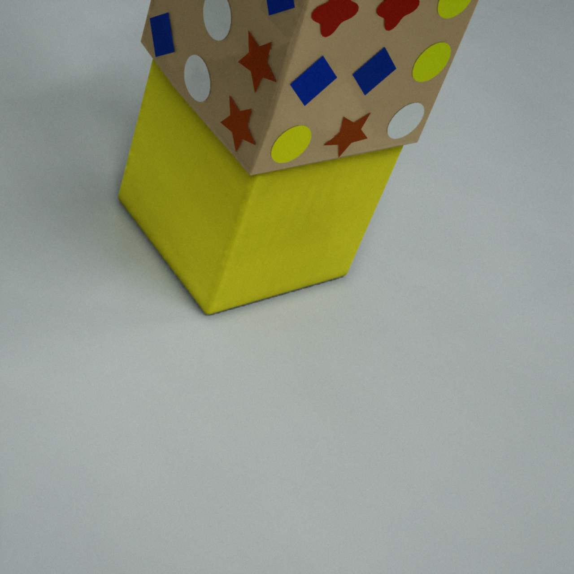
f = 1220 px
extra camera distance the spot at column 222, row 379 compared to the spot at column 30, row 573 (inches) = 2.1
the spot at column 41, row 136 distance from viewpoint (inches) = 14.0
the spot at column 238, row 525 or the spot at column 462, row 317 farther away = spot at column 462, row 317
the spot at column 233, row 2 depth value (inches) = 10.8
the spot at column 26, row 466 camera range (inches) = 10.6
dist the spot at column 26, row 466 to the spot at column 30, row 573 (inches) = 1.1
